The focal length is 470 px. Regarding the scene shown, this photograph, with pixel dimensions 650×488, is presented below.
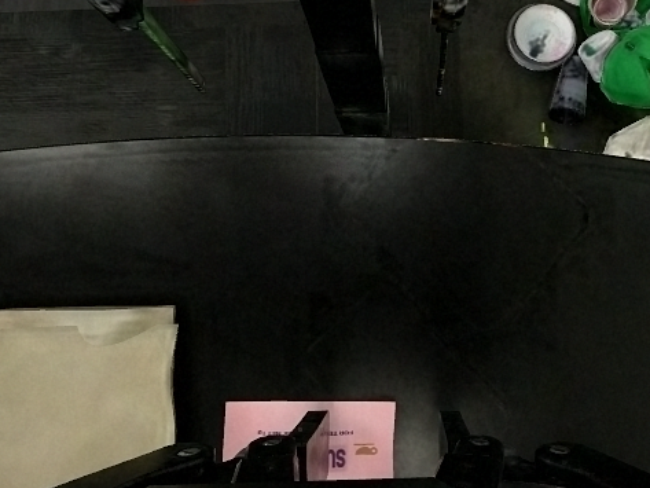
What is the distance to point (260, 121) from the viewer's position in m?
1.252

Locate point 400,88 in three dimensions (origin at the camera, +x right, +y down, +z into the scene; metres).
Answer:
(0.201, -0.403, 1.197)

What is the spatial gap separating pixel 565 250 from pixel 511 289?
0.026 meters

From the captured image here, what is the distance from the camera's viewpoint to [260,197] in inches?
7.49

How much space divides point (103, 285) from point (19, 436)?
58 millimetres

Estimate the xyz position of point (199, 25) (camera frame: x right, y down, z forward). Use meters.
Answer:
(-0.317, -0.578, 1.306)

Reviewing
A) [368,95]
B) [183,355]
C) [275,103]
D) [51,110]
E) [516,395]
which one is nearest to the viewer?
[516,395]

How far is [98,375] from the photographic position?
0.186m

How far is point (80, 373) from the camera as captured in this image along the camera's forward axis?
0.187 meters

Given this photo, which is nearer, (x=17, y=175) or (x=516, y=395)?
(x=516, y=395)

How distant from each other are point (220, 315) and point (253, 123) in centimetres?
112.7

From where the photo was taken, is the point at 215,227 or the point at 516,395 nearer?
the point at 516,395

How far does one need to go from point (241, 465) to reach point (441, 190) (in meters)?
0.122

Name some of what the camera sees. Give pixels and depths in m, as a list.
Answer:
- black tumbler (569, 110): 1.110 m
- grey round dish (539, 65): 1.129 m

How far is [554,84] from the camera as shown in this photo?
1.128m

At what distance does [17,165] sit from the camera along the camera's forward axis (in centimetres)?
20.7

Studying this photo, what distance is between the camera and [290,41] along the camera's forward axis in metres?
1.260

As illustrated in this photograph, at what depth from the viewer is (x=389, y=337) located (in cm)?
17.7
